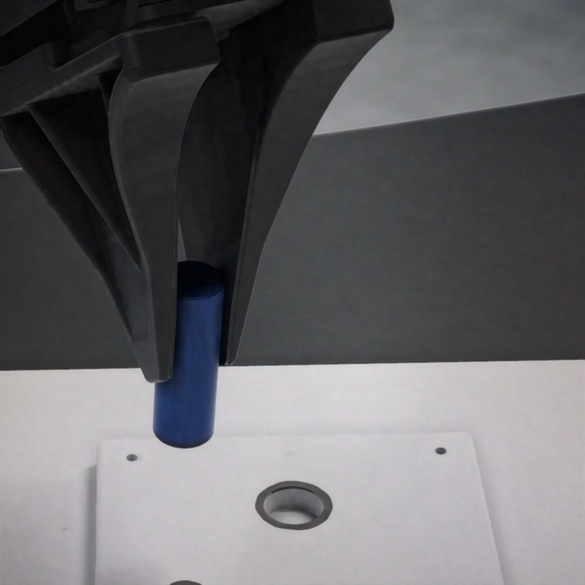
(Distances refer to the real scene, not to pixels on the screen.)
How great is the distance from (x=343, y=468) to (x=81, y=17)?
190mm

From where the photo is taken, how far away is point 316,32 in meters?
0.494

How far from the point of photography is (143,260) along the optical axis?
1.777ft

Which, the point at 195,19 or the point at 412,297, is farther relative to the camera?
the point at 412,297

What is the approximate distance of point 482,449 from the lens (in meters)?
0.676

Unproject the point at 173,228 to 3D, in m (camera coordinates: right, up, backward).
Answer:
(-0.028, 0.015, -0.537)

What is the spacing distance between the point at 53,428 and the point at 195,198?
0.135m

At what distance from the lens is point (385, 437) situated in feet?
2.184

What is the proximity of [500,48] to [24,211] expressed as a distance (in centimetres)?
179.3

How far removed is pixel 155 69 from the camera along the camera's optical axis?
0.478 metres

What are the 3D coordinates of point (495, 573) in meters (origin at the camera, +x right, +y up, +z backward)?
(0.055, -0.077, -0.615)

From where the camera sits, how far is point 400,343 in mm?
734

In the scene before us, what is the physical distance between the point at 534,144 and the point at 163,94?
0.367 m

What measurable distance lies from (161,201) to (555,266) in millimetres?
274

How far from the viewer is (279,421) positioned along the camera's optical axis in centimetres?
68.6

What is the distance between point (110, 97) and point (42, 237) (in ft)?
0.898

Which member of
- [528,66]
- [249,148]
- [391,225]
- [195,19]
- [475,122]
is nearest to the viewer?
[195,19]

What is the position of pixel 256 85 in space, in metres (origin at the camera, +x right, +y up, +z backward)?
(-0.008, 0.048, -0.526)

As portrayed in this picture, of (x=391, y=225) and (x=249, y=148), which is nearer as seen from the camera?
(x=249, y=148)

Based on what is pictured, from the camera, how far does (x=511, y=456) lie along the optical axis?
674 millimetres

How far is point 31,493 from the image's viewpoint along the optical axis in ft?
2.145

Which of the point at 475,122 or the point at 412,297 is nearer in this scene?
the point at 412,297

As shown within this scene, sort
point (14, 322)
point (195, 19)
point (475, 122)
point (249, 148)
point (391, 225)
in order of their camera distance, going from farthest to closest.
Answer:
point (475, 122), point (391, 225), point (14, 322), point (249, 148), point (195, 19)
